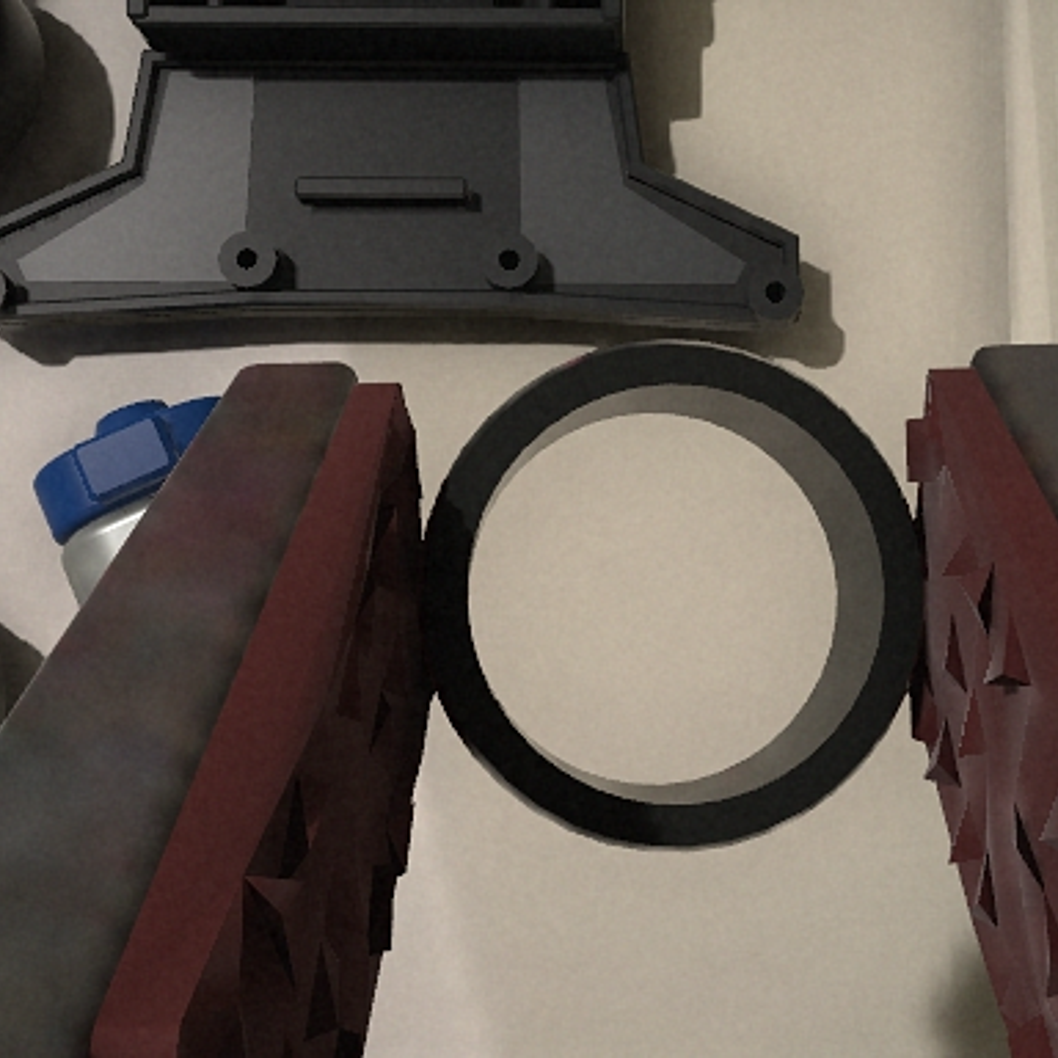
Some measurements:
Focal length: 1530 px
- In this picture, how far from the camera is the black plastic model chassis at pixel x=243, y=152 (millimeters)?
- 145 mm
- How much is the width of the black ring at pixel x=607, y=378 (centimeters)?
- 2 cm
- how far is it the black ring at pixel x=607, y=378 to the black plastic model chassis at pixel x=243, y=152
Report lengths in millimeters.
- 90 mm
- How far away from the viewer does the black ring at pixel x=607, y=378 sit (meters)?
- 0.07 m
